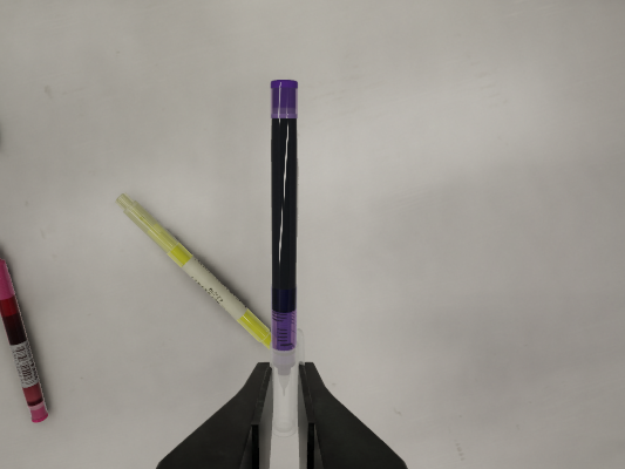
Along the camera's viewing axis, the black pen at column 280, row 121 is sixteen centimetres out.
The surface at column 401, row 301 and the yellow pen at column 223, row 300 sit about eleven centimetres from each other.
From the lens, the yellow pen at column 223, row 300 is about twenty-seven centimetres away.
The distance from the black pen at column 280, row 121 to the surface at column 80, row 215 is seventeen centimetres.
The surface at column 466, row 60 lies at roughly twenty-six centimetres from the camera.
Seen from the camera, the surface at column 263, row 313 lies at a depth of twenty-nine centimetres.
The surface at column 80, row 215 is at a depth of twenty-seven centimetres.
